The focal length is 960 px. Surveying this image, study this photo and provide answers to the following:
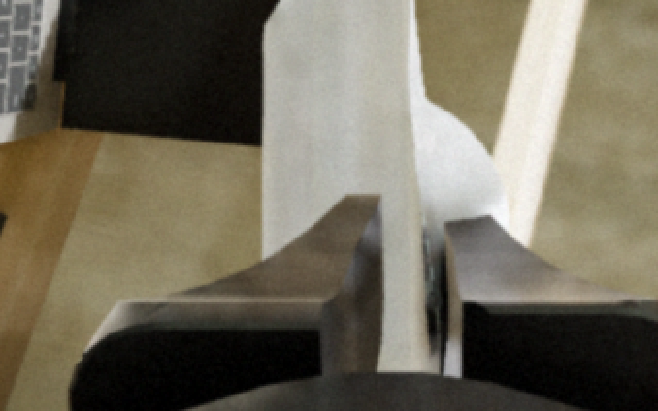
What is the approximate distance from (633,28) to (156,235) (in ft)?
1.504

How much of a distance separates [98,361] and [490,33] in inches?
30.57

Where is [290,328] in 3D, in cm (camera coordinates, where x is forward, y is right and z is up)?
(8.9, -0.3, -1.1)

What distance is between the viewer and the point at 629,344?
8.9 centimetres

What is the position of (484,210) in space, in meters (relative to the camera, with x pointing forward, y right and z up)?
(0.141, 0.023, -0.001)

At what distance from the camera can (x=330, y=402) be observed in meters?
0.070

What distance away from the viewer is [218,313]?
91mm

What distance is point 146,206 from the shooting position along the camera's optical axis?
0.874 meters

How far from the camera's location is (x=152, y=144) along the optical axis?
0.855m

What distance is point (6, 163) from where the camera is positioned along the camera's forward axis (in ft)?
2.145

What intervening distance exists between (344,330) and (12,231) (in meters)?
0.606

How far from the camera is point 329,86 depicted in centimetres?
24.7

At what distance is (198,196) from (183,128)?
0.534ft

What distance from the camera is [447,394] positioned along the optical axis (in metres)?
0.070

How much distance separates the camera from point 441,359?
13.2 cm

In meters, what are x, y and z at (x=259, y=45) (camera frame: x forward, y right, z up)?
(0.692, -0.049, 0.115)
